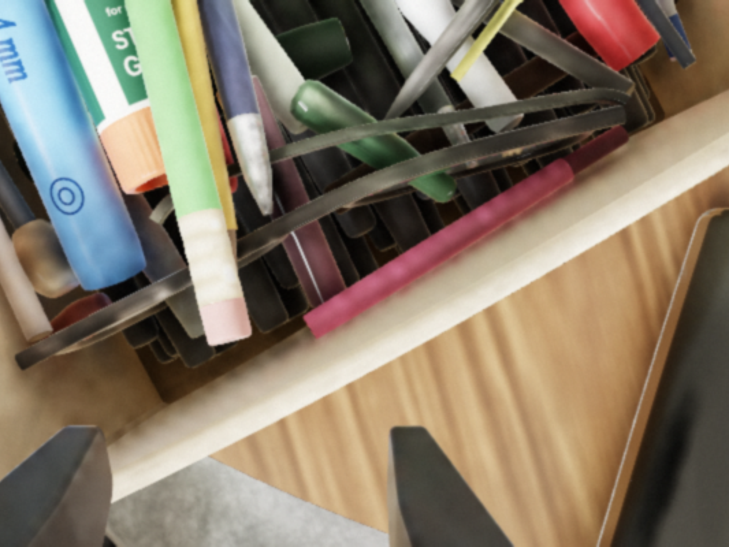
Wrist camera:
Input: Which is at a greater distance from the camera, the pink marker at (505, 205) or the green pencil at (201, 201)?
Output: The pink marker is more distant.
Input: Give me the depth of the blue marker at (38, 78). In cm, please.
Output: About 17.1 cm from the camera.
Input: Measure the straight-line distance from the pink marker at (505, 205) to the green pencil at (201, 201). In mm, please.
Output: My estimate is 74 mm.
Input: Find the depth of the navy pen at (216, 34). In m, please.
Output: About 0.174 m.
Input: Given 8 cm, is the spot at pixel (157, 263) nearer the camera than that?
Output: No.
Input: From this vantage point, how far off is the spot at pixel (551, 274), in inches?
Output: Somewhere near 9.9 in.
